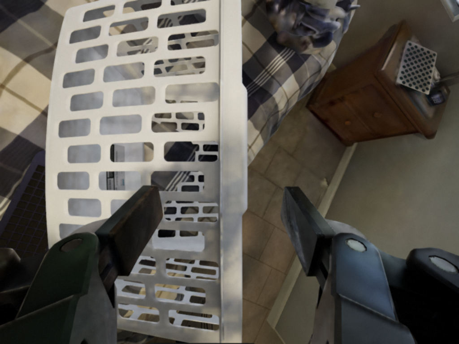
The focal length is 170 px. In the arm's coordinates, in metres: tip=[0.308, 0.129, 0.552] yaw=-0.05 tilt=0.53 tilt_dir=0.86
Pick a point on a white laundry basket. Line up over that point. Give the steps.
White laundry basket: at (95, 152)
Where the gripper would land: (178, 177)
Gap right in the image ≈ -0.152 m
Gap up in the image ≈ 0.050 m
Image right, in the arm's axes = (cos(yaw), sin(yaw)) = (cos(-0.05), sin(-0.05)) = (0.999, -0.050)
Image up, in the arm's axes = (-sin(yaw), cos(yaw)) = (0.050, 0.999)
Move = gap right × image right + gap up × image up = -0.152 × (0.999, -0.050) + 0.050 × (0.050, 0.999) = (-0.149, 0.058) m
Target = tip + move = (0.308, 0.129) + (-0.149, 0.058) = (0.159, 0.187) m
Length of the move = √((-0.149)² + 0.058²) = 0.160 m
Lined up already (within 0.02 m)? 0.160 ≥ 0.02, so no
